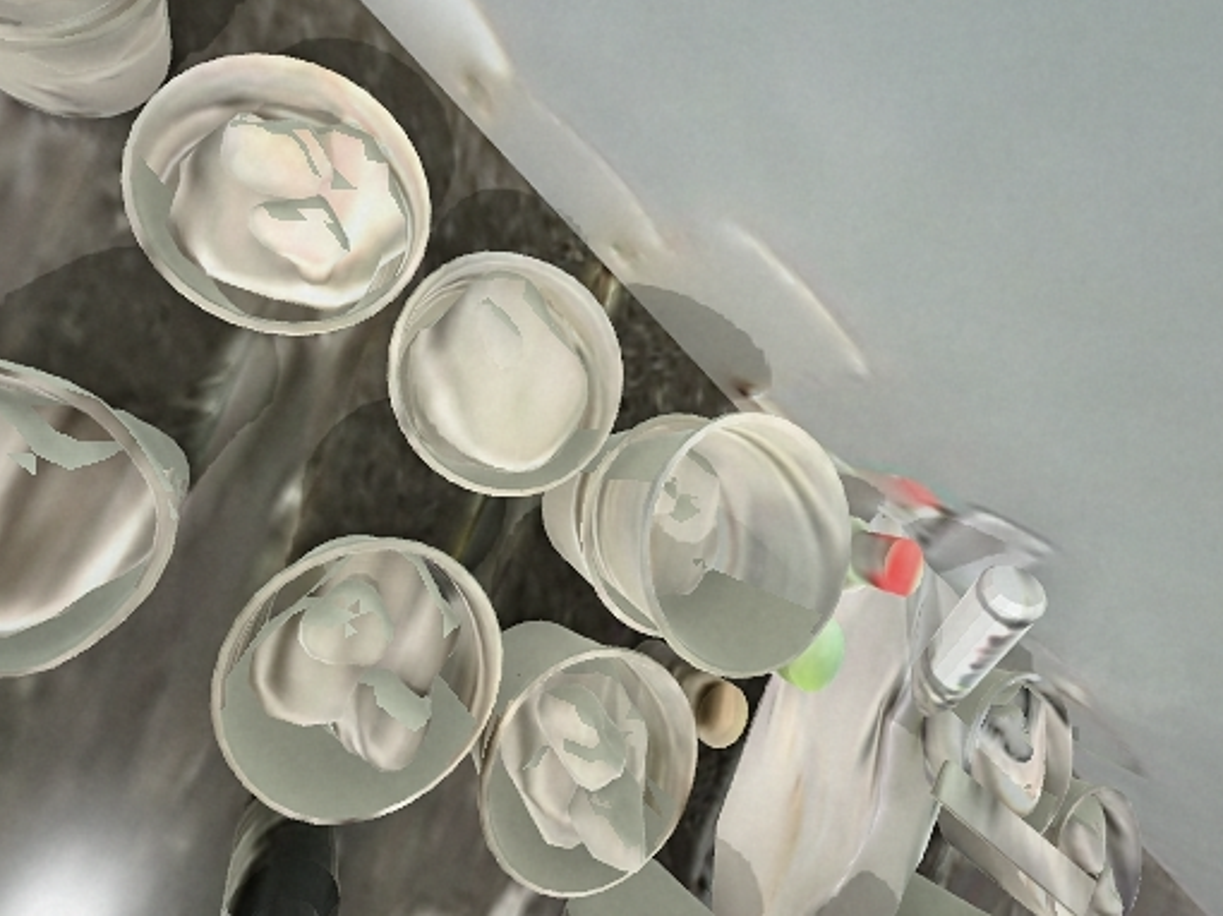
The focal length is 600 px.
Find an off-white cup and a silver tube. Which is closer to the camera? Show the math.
Off-white cup: pixel (523, 334), depth ≈ 14.9 cm
Silver tube: pixel (1001, 605), depth ≈ 17.3 cm
Compare the depths: 14.9 < 17.3
Closer: off-white cup
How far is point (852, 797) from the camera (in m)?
0.203
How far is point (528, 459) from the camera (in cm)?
14.9
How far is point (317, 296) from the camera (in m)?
0.134
